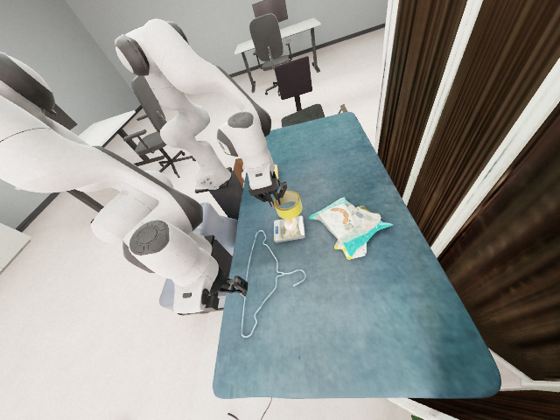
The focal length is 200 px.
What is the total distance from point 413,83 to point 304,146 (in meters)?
0.643

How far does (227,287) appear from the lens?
20.28 inches

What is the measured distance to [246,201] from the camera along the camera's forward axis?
39.62 inches

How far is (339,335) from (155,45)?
94.0 centimetres

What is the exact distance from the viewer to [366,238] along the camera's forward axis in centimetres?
69.5

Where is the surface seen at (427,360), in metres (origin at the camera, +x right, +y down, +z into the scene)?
(0.360, 0.367, 0.482)

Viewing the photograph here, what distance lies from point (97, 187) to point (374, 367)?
85.7cm

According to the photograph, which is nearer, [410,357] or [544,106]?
[544,106]

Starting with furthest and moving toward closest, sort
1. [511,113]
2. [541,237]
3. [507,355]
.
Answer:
1. [507,355]
2. [541,237]
3. [511,113]

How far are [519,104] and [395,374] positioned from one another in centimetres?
67.4

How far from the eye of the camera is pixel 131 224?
21.92 inches

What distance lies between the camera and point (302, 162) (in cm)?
109.6

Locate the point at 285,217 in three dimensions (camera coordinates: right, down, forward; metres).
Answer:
(0.022, 0.028, 0.749)

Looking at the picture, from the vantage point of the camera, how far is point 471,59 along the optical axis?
0.667 meters

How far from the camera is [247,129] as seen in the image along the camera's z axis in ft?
1.621

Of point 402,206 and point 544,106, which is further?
point 402,206

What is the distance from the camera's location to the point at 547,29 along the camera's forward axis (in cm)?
37.4
